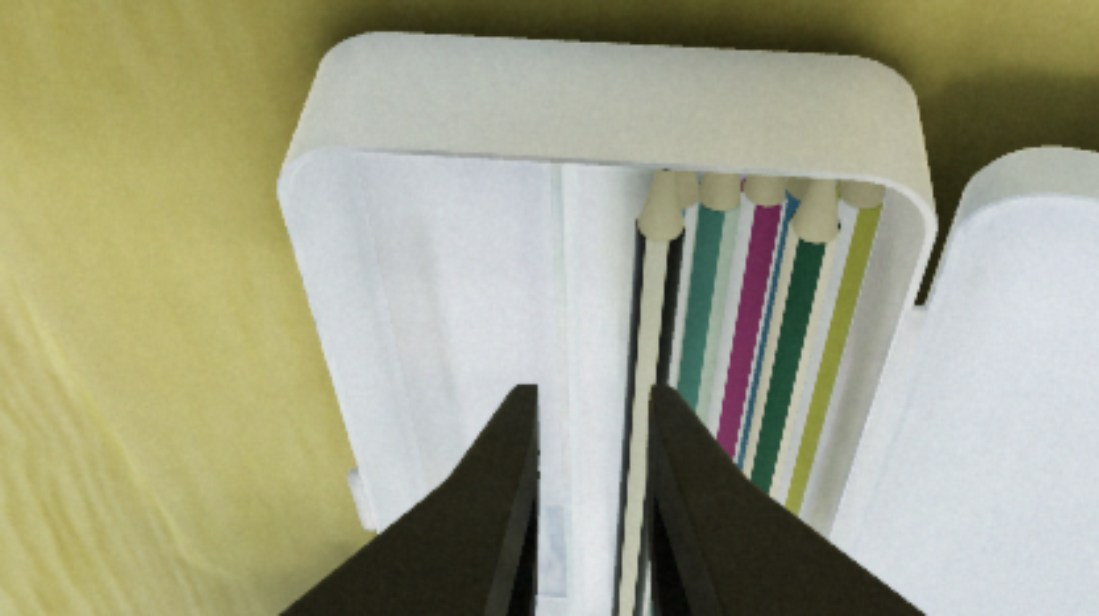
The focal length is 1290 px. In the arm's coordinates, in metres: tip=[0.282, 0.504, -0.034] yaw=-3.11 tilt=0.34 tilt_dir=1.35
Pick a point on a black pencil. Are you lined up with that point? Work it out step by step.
Black pencil: at (652, 304)
Where the gripper would land: (617, 157)
Gap right in the picture ~ 0.006 m
Gap up in the picture ~ -0.017 m
Picture right, in the arm's axes = (cos(yaw), sin(yaw)) = (cos(-3.11), sin(-3.11)) = (-1.000, -0.032)
Picture up, in the arm's axes = (-sin(yaw), cos(yaw)) = (0.032, -1.000)
Move = gap right * picture right + gap up * picture up = 0.006 * (-1.000, -0.032) + (-0.017) * (0.032, -1.000) = (-0.007, 0.017) m
Goal = tip + move = (0.282, 0.504) + (-0.007, 0.017) = (0.275, 0.521) m
Distance to move = sqrt((-0.007)**2 + 0.017**2) = 0.018 m
Lined up (within 0.02 m)? 0.018 < 0.02, so yes
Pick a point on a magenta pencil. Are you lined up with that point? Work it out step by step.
Magenta pencil: at (747, 317)
Where the gripper would land: (617, 157)
Gap right in the picture ~ 0.023 m
Gap up in the picture ~ -0.028 m
Picture right, in the arm's axes = (cos(yaw), sin(yaw)) = (cos(-3.11), sin(-3.11)) = (-1.000, -0.032)
Picture up, in the arm's axes = (-sin(yaw), cos(yaw)) = (0.032, -1.000)
Move = gap right * picture right + gap up * picture up = 0.023 * (-1.000, -0.032) + (-0.028) * (0.032, -1.000) = (-0.024, 0.027) m
Goal = tip + move = (0.282, 0.504) + (-0.024, 0.027) = (0.258, 0.531) m
Distance to move = sqrt((-0.024)**2 + 0.027**2) = 0.036 m
Lined up (within 0.02 m)? 0.036 >= 0.02, so no
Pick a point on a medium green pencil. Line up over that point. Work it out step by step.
Medium green pencil: at (702, 280)
Where the gripper would land: (617, 157)
Gap right in the picture ~ 0.014 m
Gap up in the picture ~ -0.019 m
Picture right, in the arm's axes = (cos(yaw), sin(yaw)) = (cos(-3.11), sin(-3.11)) = (-1.000, -0.032)
Picture up, in the arm's axes = (-sin(yaw), cos(yaw)) = (0.032, -1.000)
Move = gap right * picture right + gap up * picture up = 0.014 * (-1.000, -0.032) + (-0.019) * (0.032, -1.000) = (-0.015, 0.019) m
Goal = tip + move = (0.282, 0.504) + (-0.015, 0.019) = (0.267, 0.523) m
Distance to move = sqrt((-0.015)**2 + 0.019**2) = 0.024 m
Lined up before moving (within 0.02 m)? 0.024 >= 0.02, so no
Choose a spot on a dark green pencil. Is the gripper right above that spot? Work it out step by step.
Dark green pencil: at (786, 372)
Where the gripper would land: (617, 157)
Gap right in the picture ~ 0.030 m
Gap up in the picture ~ -0.033 m
Picture right, in the arm's axes = (cos(yaw), sin(yaw)) = (cos(-3.11), sin(-3.11)) = (-1.000, -0.032)
Picture up, in the arm's axes = (-sin(yaw), cos(yaw)) = (0.032, -1.000)
Move = gap right * picture right + gap up * picture up = 0.030 * (-1.000, -0.032) + (-0.033) * (0.032, -1.000) = (-0.031, 0.032) m
Goal = tip + move = (0.282, 0.504) + (-0.031, 0.032) = (0.251, 0.536) m
Distance to move = sqrt((-0.031)**2 + 0.032**2) = 0.045 m
Lined up (within 0.02 m)? 0.045 >= 0.02, so no
